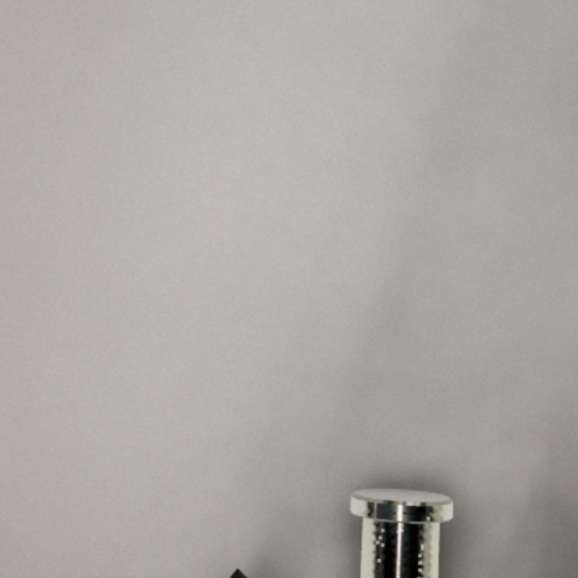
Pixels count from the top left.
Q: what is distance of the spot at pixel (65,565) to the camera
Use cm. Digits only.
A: 13.0
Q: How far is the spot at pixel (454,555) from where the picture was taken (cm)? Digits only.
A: 12.7
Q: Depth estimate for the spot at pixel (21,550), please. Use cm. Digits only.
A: 13.1
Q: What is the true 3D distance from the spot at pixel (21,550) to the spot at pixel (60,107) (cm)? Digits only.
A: 7.7
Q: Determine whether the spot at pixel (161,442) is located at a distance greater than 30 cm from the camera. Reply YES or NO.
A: NO.
